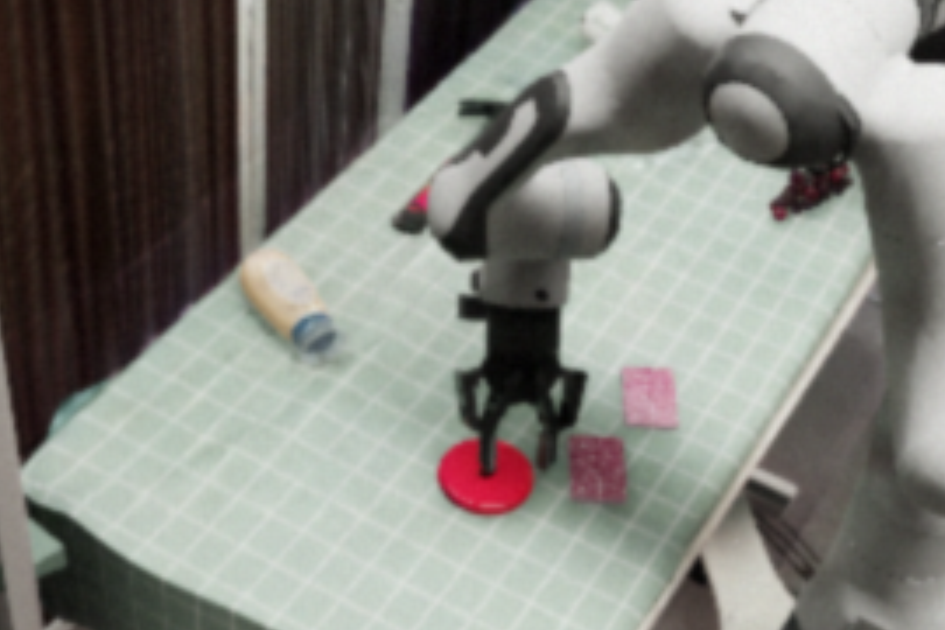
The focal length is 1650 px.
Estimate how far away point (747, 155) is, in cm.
119.8
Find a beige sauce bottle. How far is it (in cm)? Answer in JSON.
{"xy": [274, 274], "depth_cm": 180.4}
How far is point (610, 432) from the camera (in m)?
1.767
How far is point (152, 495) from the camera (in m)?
1.624
